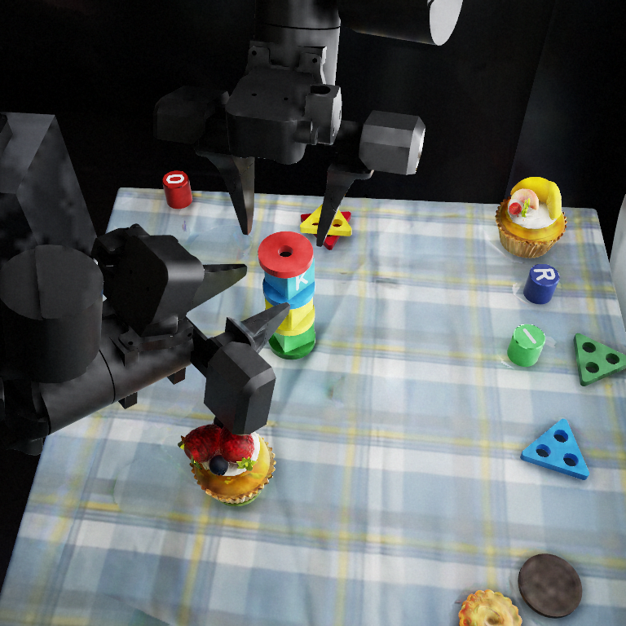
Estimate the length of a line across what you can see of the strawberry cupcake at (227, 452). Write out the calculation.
Physical size ≈ 6.3 cm
Edges: (211, 423), (252, 497)
Size in the image = √((252 − 211)² + (497 − 423)²) = 85 px
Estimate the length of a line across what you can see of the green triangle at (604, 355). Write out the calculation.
Physical size ≈ 4.2 cm
Edges: (576, 360), (621, 353)
Size in the image = √((621 − 576)² + (360 − 353)²) = 46 px
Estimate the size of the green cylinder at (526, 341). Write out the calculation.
Physical size ≈ 3.9 cm
Edges: (517, 365), (534, 325)
Size in the image = √((534 − 517)² + (365 − 325)²) = 43 px
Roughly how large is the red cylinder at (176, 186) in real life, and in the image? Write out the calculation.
Physical size ≈ 4.0 cm
Edges: (173, 171), (181, 208)
Size in the image = √((181 − 173)² + (208 − 171)²) = 38 px
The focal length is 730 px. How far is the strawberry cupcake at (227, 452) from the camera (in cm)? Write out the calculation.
Distance from the camera = focal length × physical size ÷ size in the image = 730 × 6.3 ÷ 85 = 54.1 cm
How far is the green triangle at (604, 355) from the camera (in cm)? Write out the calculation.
Distance from the camera = focal length × physical size ÷ size in the image = 730 × 4.2 ÷ 46 = 66.7 cm
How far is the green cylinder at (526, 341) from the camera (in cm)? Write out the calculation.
Distance from the camera = focal length × physical size ÷ size in the image = 730 × 3.9 ÷ 43 = 66.2 cm
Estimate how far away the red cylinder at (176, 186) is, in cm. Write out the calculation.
Distance from the camera = focal length × physical size ÷ size in the image = 730 × 4.0 ÷ 38 = 76.8 cm
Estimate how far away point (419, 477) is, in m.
0.590
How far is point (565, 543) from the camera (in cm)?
55.7
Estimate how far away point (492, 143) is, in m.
1.135
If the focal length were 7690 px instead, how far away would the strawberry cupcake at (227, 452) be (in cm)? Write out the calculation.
Distance from the camera = focal length × physical size ÷ size in the image = 7690 × 6.3 ÷ 85 = 570.0 cm
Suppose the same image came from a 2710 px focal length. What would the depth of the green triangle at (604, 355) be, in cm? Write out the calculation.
Distance from the camera = focal length × physical size ÷ size in the image = 2710 × 4.2 ÷ 46 = 247.4 cm
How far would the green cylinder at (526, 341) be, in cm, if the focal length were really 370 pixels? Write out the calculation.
Distance from the camera = focal length × physical size ÷ size in the image = 370 × 3.9 ÷ 43 = 33.6 cm
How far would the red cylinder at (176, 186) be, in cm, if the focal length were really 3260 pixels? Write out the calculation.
Distance from the camera = focal length × physical size ÷ size in the image = 3260 × 4.0 ÷ 38 = 343.2 cm
